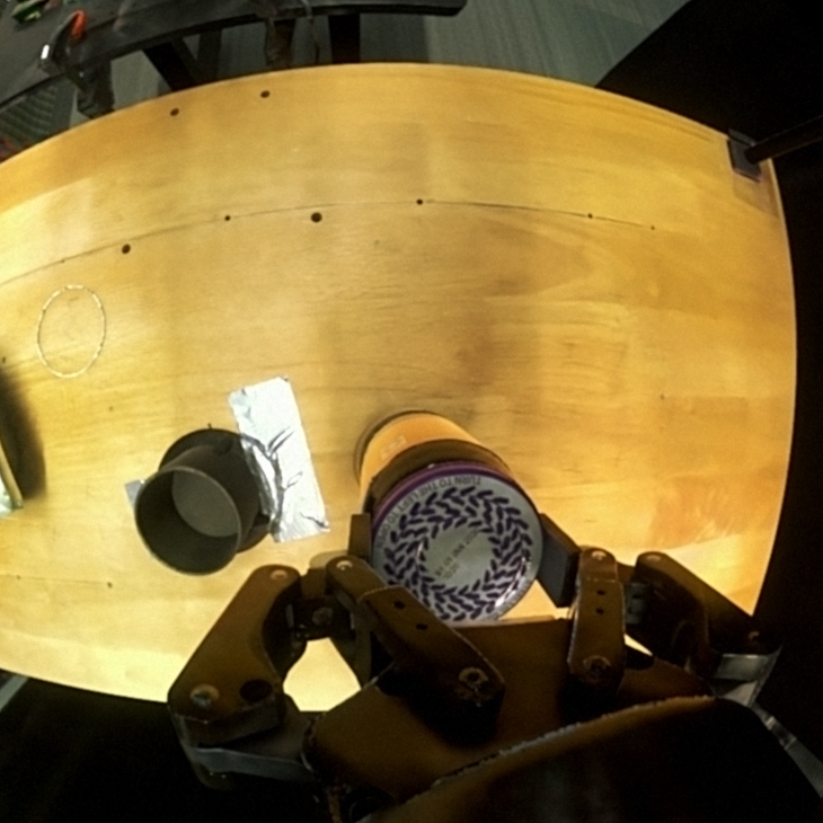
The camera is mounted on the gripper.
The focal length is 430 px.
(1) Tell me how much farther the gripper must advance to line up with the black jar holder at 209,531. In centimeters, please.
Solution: About 14.8 cm
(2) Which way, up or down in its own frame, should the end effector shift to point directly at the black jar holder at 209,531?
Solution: Down
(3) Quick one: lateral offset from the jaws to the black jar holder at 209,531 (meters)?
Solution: Left: 0.163 m
